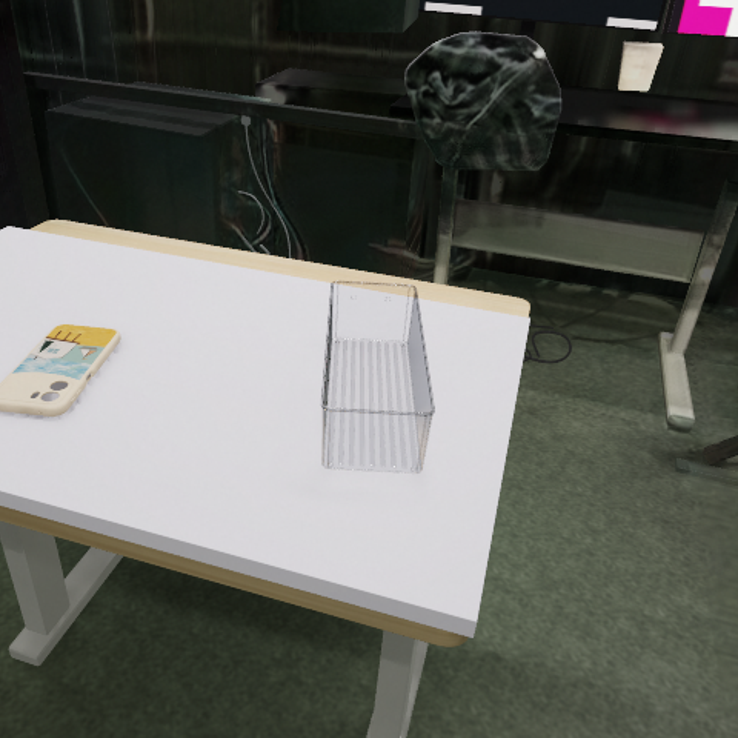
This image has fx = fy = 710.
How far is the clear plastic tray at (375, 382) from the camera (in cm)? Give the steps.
Physical size ≈ 10.6 cm
Edge pixels: (323, 374), (430, 380)
Size in the image = √((430 − 323)² + (380 − 374)²) = 107 px
Distance from the camera = focal length × physical size ÷ size in the image = 710 × 10.6 ÷ 107 = 70.3 cm
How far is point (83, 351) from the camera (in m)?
0.783
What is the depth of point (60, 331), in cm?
81.7
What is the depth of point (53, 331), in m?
0.816
